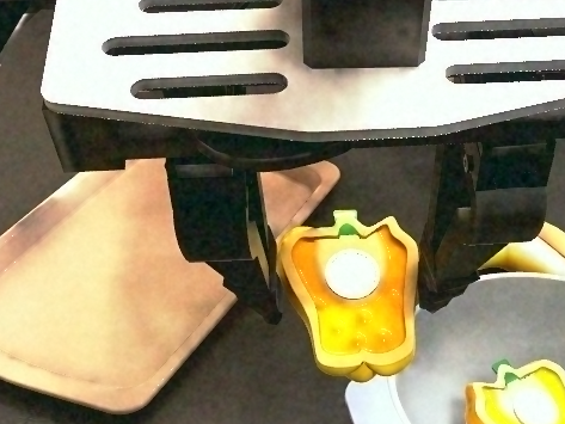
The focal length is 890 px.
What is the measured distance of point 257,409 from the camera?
0.41 metres

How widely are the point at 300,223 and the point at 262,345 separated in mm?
83

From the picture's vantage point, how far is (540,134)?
0.22 m

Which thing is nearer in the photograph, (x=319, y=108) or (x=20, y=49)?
(x=319, y=108)

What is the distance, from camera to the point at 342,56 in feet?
0.67

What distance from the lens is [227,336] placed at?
442 mm

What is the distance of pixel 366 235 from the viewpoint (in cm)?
30.5

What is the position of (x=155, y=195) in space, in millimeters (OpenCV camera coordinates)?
(-75, -10, 534)

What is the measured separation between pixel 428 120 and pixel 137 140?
0.07m

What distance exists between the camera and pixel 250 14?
0.22 metres

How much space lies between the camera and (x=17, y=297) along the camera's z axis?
18.41 inches

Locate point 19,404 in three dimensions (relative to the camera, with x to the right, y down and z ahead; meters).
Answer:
(-0.121, 0.088, 0.414)

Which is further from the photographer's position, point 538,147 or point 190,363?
point 190,363

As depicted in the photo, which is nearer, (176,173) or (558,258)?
(176,173)

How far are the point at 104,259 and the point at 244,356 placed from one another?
107 mm

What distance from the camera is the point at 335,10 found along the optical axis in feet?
0.63

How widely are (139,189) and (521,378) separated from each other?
0.26 metres
